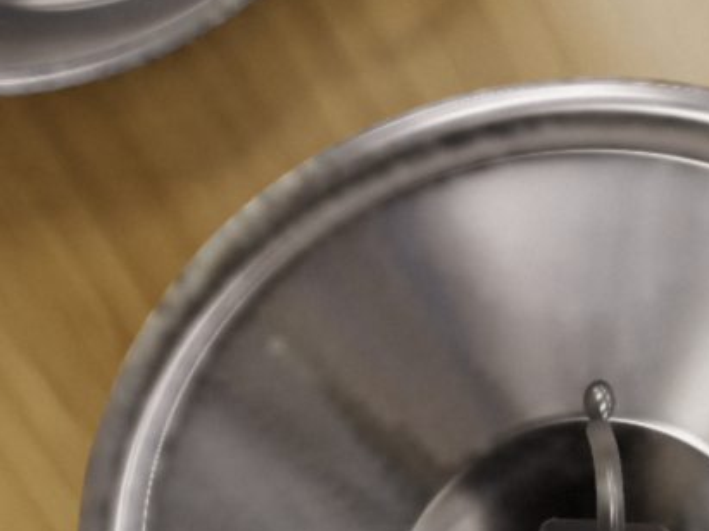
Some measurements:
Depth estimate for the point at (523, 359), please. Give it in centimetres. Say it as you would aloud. seventeen centimetres
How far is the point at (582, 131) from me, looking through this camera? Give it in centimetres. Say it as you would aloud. seventeen centimetres
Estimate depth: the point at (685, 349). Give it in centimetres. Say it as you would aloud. seventeen centimetres
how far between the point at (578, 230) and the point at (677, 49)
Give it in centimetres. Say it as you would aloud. nine centimetres
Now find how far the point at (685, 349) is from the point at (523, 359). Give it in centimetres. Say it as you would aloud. two centimetres
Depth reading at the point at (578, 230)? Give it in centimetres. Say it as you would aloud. seventeen centimetres
